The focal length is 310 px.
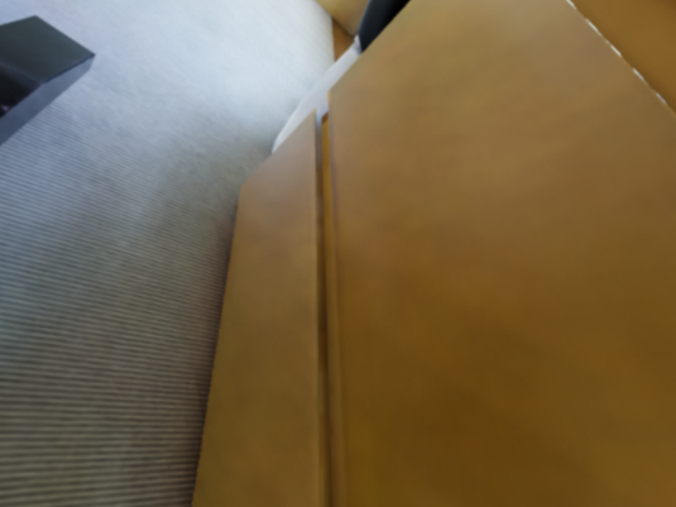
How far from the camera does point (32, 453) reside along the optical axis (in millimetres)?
276

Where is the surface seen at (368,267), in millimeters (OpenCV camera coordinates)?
(19, 10, 236)

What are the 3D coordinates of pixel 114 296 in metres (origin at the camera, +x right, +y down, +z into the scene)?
(-0.296, 0.055, 0.373)

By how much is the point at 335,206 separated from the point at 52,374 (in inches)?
13.96

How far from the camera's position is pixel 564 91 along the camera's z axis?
17.3 cm

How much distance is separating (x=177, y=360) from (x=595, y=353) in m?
0.432

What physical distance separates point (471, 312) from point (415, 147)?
133mm

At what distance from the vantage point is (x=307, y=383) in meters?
0.249

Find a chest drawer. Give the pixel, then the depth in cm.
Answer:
[255,477], 25.8 cm

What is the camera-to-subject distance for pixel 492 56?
21.4 cm

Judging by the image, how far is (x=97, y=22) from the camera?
0.504 m

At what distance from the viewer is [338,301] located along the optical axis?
0.249m

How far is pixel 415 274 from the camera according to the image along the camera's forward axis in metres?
0.204

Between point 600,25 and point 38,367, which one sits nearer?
point 600,25

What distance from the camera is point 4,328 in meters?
0.290

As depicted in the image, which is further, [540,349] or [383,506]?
[383,506]

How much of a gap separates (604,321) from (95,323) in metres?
0.461

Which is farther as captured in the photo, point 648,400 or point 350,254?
point 350,254
